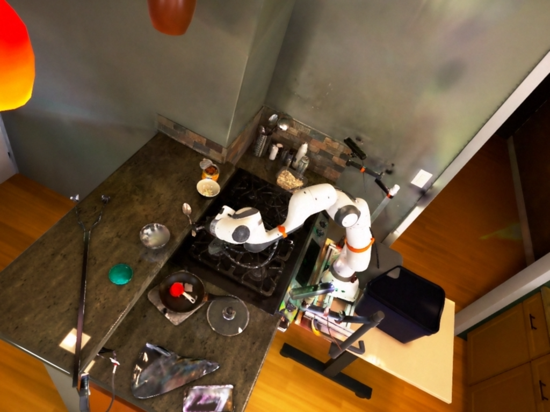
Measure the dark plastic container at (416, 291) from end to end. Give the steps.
Real span ≈ 34.6 cm
Opposite edges: (380, 274), (441, 314)
Span in the image = √((441 - 380)² + (314 - 274)²) = 73 px
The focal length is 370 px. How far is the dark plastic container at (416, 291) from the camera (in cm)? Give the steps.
Distance from the camera = focal length · real span / span in the image = 370 · 34.6 / 73 = 175.4 cm
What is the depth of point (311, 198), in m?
1.450
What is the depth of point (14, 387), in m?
2.028
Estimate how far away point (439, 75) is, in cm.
184.8
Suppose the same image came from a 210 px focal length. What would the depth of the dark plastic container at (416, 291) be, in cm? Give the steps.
Distance from the camera = focal length · real span / span in the image = 210 · 34.6 / 73 = 99.5 cm
